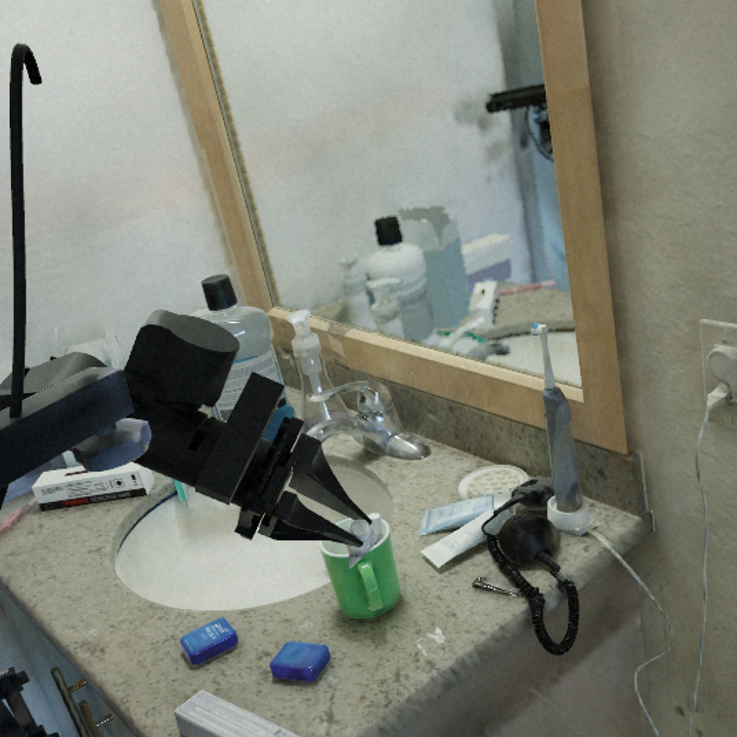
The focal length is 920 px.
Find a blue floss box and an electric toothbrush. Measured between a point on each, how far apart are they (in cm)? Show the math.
Blue floss box: at (296, 668), depth: about 90.3 cm
Electric toothbrush: at (572, 491), depth: about 106.3 cm
Gap across the image: about 32.5 cm
Depth gap = 106.3 - 90.3 = 16.0 cm
Distance = sqrt(gap across the image^2 + depth gap^2) = sqrt(32.5^2 + 16.0^2) = 36.2 cm
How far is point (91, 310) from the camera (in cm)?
147.5
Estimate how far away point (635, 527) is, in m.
1.075
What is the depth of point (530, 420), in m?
1.162
